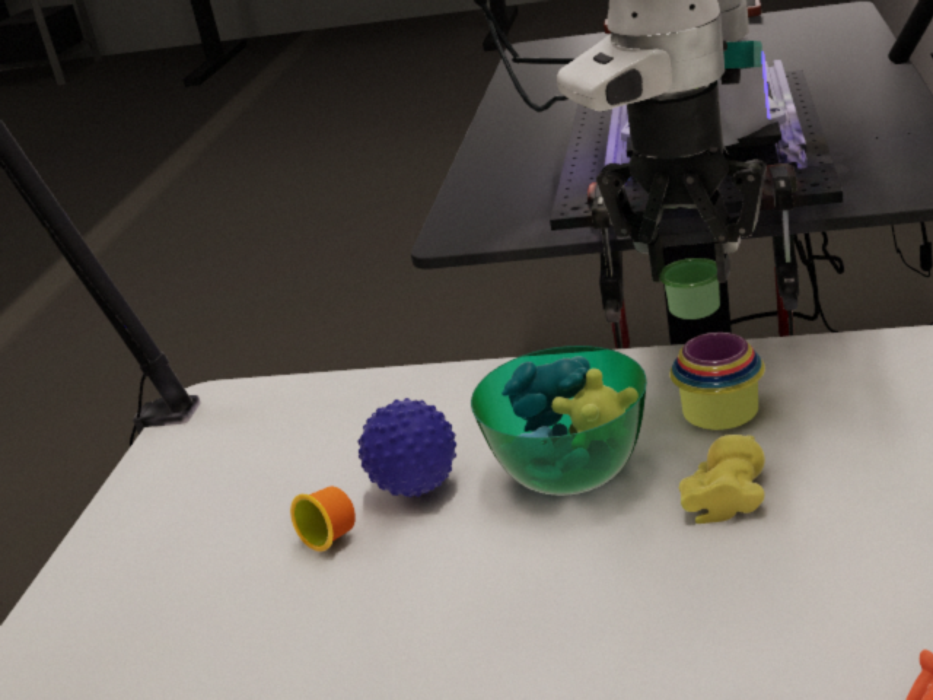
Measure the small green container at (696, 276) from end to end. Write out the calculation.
Physical size ≈ 4.5 cm
Edge pixels: (666, 291), (718, 286)
Size in the image = sqrt((718 - 666)^2 + (291 - 286)^2) = 52 px
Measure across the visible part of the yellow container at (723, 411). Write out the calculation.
Physical size ≈ 6.9 cm
Edge pixels: (681, 400), (757, 392)
Size in the image = sqrt((757 - 681)^2 + (400 - 392)^2) = 76 px
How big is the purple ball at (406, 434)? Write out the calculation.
Physical size ≈ 8.5 cm
Edge pixels: (406, 398), (406, 497)
Size in the image = 497 - 398 = 99 px
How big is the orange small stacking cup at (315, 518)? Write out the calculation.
Physical size ≈ 5.5 cm
Edge pixels: (297, 534), (346, 494)
Size in the image = sqrt((346 - 297)^2 + (534 - 494)^2) = 63 px
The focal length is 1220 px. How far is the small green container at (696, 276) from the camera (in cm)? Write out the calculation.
Depth = focal length * physical size / size in the image = 1220 * 4.5 / 52 = 105.6 cm
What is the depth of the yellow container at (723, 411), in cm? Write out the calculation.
Depth = focal length * physical size / size in the image = 1220 * 6.9 / 76 = 110.8 cm
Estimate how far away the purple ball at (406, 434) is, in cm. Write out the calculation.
Depth = focal length * physical size / size in the image = 1220 * 8.5 / 99 = 104.7 cm
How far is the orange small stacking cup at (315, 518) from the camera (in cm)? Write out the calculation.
Depth = focal length * physical size / size in the image = 1220 * 5.5 / 63 = 106.5 cm
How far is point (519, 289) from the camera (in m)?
2.90
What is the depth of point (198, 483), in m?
1.14
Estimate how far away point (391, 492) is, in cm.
105.3
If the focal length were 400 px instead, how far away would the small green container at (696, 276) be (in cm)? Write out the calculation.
Depth = focal length * physical size / size in the image = 400 * 4.5 / 52 = 34.6 cm
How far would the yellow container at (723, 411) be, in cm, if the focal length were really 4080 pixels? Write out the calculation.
Depth = focal length * physical size / size in the image = 4080 * 6.9 / 76 = 370.4 cm
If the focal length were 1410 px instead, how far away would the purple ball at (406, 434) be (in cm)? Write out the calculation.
Depth = focal length * physical size / size in the image = 1410 * 8.5 / 99 = 121.1 cm
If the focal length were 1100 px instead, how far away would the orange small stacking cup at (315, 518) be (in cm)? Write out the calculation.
Depth = focal length * physical size / size in the image = 1100 * 5.5 / 63 = 96.0 cm
